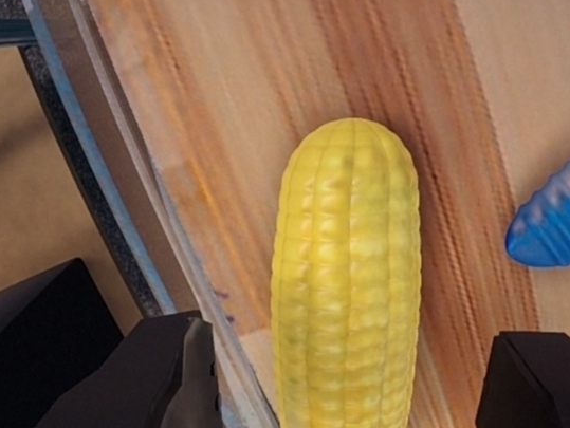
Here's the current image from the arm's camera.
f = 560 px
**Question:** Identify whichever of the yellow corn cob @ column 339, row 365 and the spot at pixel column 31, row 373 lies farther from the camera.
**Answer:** The spot at pixel column 31, row 373.

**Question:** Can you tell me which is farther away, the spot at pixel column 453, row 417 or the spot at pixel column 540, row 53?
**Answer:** The spot at pixel column 453, row 417.

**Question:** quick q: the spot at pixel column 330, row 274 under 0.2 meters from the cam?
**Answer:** Yes.

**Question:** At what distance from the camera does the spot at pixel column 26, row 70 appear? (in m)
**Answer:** 0.481 meters.

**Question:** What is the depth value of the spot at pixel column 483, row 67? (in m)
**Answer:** 0.117 meters.

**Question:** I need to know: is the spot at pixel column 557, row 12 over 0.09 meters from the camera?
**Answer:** Yes.

